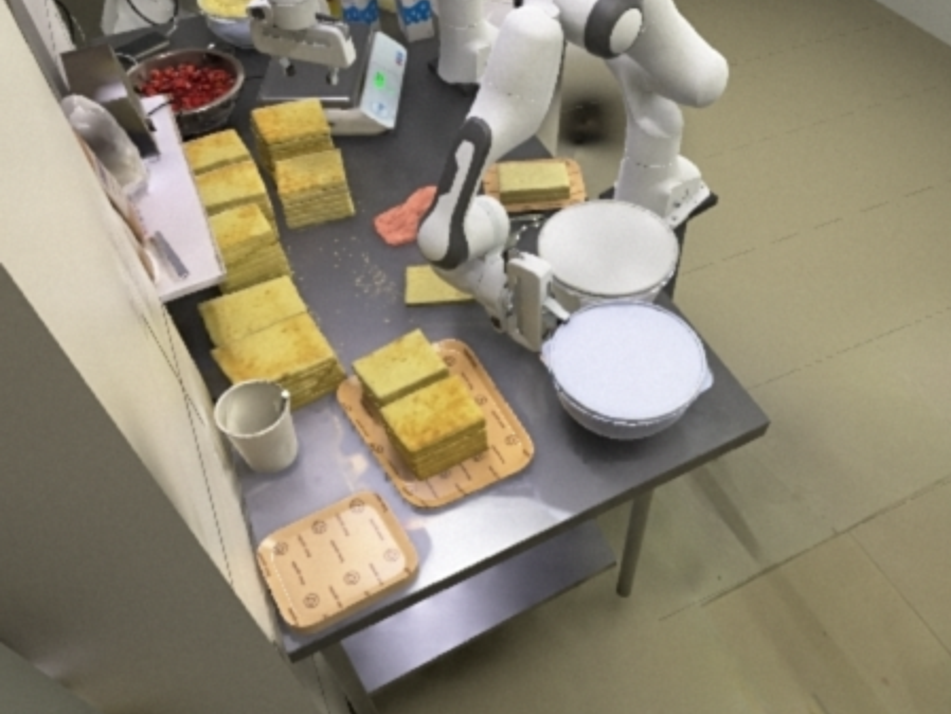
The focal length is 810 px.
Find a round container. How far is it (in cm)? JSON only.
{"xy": [653, 350], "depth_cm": 136.1}
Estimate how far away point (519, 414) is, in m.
1.444
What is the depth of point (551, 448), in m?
1.401
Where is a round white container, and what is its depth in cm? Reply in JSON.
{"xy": [640, 261], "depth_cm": 151.2}
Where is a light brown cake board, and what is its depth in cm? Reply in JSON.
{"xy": [301, 577], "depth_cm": 122.7}
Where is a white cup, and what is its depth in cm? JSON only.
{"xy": [255, 412], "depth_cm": 136.8}
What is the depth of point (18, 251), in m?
0.607
